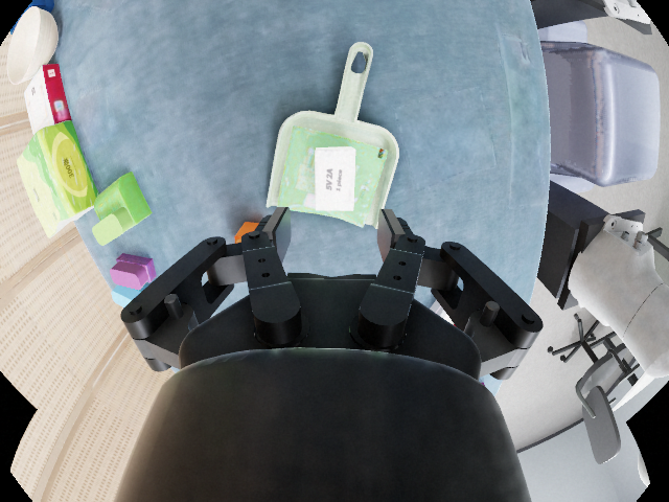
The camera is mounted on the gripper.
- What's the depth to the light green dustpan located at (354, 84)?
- 8.2 in
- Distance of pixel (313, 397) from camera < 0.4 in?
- nope
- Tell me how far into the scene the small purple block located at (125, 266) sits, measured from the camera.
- 12.0 in
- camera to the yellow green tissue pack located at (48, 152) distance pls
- 7.0 in
